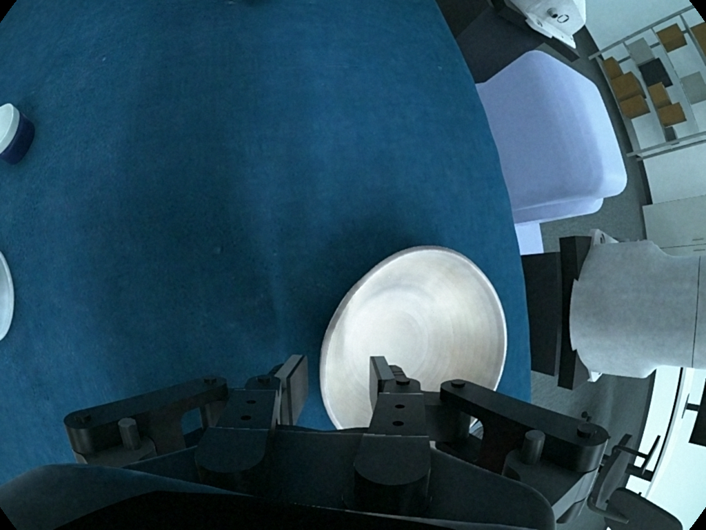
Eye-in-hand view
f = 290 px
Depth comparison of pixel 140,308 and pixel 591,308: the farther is pixel 591,308.
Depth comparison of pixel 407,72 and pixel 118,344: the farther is pixel 407,72.
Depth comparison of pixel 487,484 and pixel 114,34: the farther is pixel 114,34.
